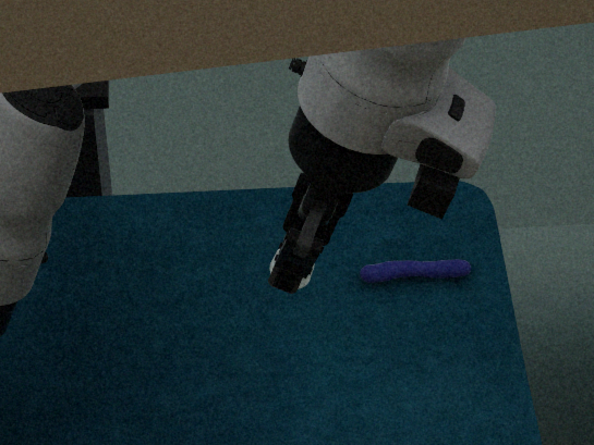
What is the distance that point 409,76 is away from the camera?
1270mm

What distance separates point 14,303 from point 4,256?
0.231 ft

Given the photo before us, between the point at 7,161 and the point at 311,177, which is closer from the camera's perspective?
the point at 311,177

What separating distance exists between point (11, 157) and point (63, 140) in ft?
0.13

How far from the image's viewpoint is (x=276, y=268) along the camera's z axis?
144.1 centimetres

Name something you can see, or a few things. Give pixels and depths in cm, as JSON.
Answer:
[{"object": "purple cylinder", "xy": [446, 267], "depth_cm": 183.0}]

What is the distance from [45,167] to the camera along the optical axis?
1457 mm

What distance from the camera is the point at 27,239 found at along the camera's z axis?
150.3cm

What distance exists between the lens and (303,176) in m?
1.38

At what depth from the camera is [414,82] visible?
1.27 metres

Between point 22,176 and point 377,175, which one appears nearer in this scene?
point 377,175

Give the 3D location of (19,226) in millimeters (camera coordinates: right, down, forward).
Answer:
(-204, 3, 1489)

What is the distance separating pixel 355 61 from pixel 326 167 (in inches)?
3.78

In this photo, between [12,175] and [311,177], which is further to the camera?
[12,175]

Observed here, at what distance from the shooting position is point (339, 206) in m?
1.39

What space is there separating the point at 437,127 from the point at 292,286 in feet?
0.64

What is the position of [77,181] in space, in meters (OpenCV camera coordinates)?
(-0.224, -0.042, 2.073)

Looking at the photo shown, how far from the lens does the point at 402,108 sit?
50.67 inches
